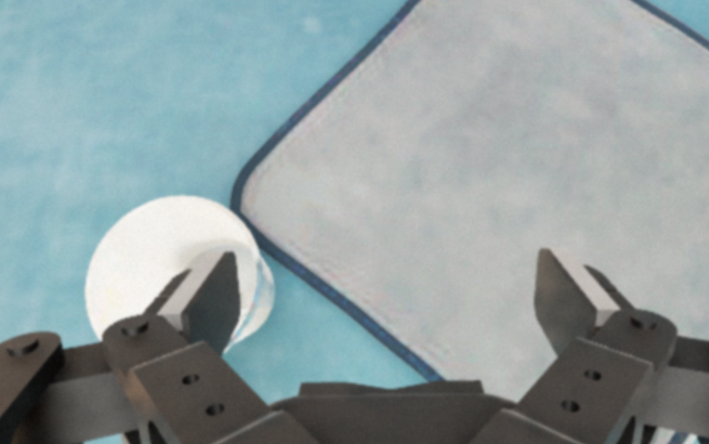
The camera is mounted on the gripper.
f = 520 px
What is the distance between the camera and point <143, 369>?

8.5 cm

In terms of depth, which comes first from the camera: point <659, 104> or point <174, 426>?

Point <174, 426>

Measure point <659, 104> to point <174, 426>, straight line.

36.2 cm

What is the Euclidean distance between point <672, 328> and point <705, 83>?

31.5 cm

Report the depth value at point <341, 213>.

33.0 cm

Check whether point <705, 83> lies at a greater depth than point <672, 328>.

Yep

